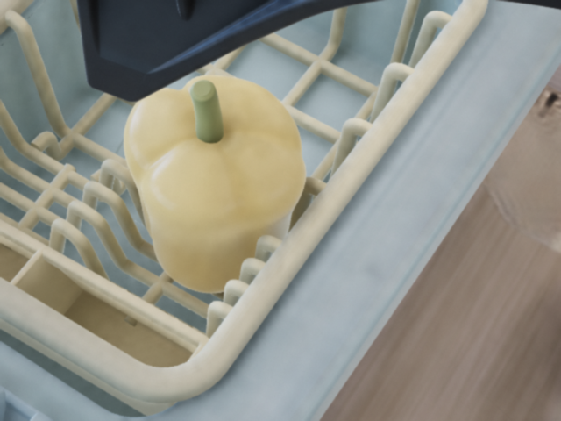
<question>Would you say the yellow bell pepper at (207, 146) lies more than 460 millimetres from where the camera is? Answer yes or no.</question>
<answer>no</answer>
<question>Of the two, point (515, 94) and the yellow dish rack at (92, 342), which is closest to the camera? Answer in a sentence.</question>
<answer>Depth-wise, of point (515, 94) and the yellow dish rack at (92, 342), the nearer is the yellow dish rack at (92, 342).</answer>
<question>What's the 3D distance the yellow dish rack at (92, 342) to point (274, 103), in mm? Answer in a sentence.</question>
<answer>The straight-line distance between the yellow dish rack at (92, 342) and point (274, 103) is 83 millimetres.</answer>
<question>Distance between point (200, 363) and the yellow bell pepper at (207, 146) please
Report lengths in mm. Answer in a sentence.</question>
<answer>The distance of point (200, 363) from the yellow bell pepper at (207, 146) is about 59 millimetres.</answer>
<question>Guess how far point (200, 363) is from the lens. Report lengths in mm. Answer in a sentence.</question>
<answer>From the viewpoint of this photo, point (200, 363) is 297 millimetres away.</answer>
